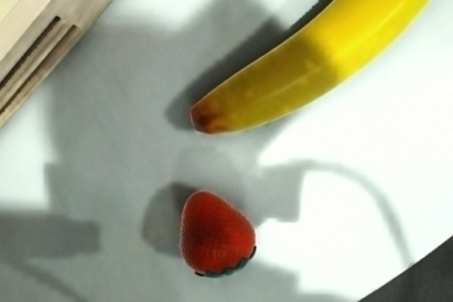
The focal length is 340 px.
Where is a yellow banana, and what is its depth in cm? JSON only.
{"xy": [395, 8], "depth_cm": 15.2}
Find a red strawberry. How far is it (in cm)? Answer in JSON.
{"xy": [212, 255], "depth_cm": 17.9}
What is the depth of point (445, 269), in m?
1.06
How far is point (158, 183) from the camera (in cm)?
21.3
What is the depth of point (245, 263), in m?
0.19
